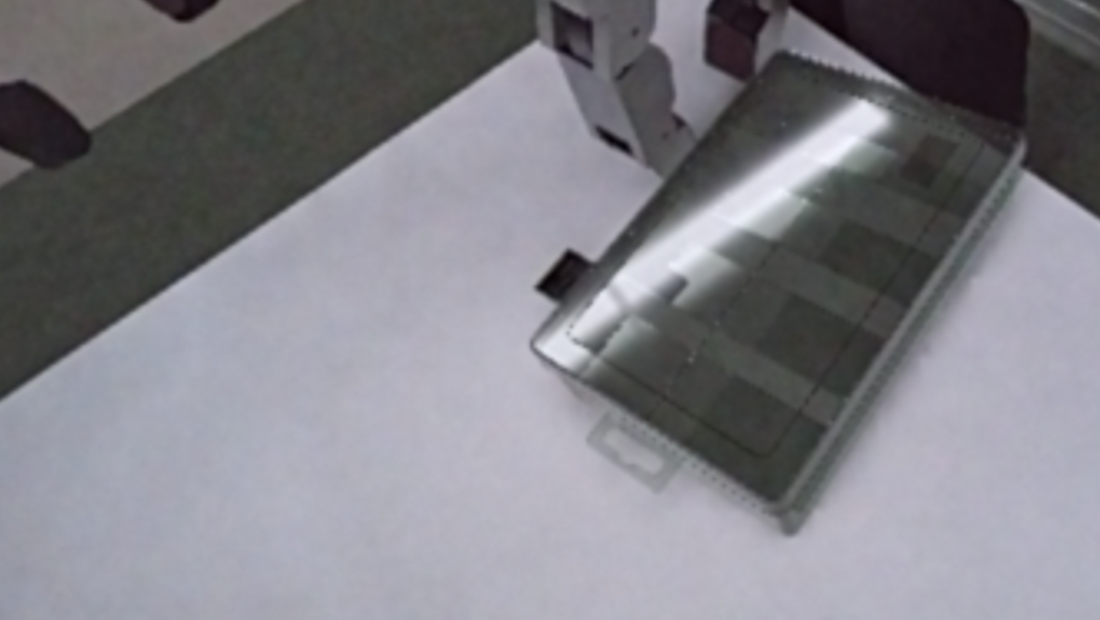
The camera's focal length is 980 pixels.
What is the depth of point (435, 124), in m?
0.60
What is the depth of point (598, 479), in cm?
42.7
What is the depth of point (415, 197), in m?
0.56
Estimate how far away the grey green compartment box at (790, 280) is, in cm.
44.3
